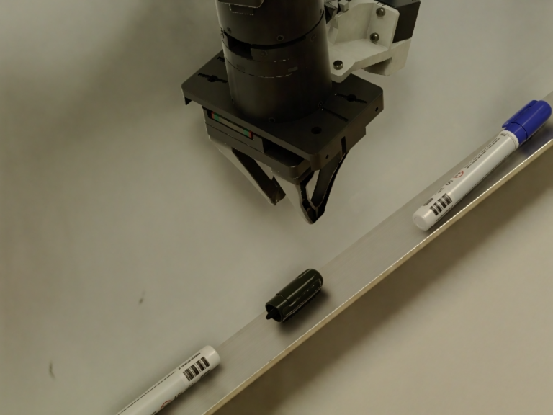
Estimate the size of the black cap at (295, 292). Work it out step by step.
True size ≈ 4.7 cm
Endpoints: (266, 318), (319, 273)
Size in pixels = √((319 − 266)² + (318 − 273)²) = 70 px
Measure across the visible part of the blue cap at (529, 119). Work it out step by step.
True size ≈ 1.8 cm
Endpoints: (519, 109), (538, 128)
Size in pixels = √((538 − 519)² + (128 − 109)²) = 27 px
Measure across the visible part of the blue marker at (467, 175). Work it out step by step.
True size ≈ 1.4 cm
Endpoints: (462, 169), (476, 184)
Size in pixels = √((476 − 462)² + (184 − 169)²) = 21 px
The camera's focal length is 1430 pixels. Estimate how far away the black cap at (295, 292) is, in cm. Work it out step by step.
Depth = focal length × true size ÷ size in pixels = 1430 × 4.7 ÷ 70 = 96.0 cm
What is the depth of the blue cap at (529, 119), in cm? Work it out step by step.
Depth = focal length × true size ÷ size in pixels = 1430 × 1.8 ÷ 27 = 95.3 cm
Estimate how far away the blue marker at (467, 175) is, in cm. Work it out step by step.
Depth = focal length × true size ÷ size in pixels = 1430 × 1.4 ÷ 21 = 95.3 cm
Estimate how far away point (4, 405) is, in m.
0.837
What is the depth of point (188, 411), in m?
0.864
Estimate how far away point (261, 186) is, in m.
0.855
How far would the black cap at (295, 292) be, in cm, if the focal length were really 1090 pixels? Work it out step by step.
Depth = focal length × true size ÷ size in pixels = 1090 × 4.7 ÷ 70 = 73.2 cm
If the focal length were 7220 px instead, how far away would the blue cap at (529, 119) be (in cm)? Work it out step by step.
Depth = focal length × true size ÷ size in pixels = 7220 × 1.8 ÷ 27 = 481.3 cm
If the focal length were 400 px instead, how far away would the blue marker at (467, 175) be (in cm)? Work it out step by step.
Depth = focal length × true size ÷ size in pixels = 400 × 1.4 ÷ 21 = 26.7 cm
